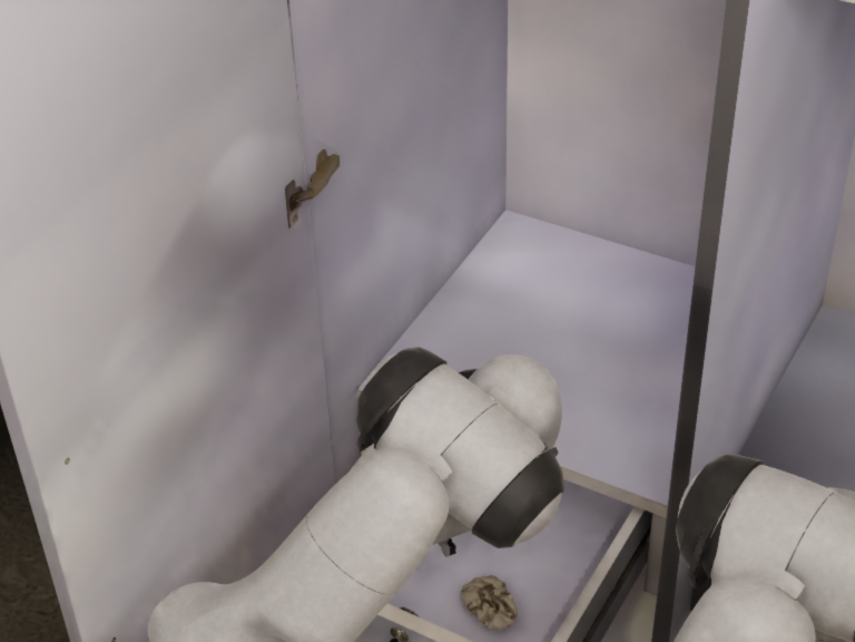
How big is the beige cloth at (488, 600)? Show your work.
Actual span ≈ 8.2 cm
Opposite edges: (475, 578), (505, 628)
Span in the image = √((505 - 475)² + (628 - 578)²) = 58 px
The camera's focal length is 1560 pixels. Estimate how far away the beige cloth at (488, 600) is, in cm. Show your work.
Distance from the camera = focal length × actual span / span in the image = 1560 × 8.2 / 58 = 220.6 cm
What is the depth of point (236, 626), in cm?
146.8
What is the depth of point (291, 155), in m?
1.898
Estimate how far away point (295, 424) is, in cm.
214.2
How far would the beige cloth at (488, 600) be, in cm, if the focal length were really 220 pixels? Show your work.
Distance from the camera = focal length × actual span / span in the image = 220 × 8.2 / 58 = 31.1 cm
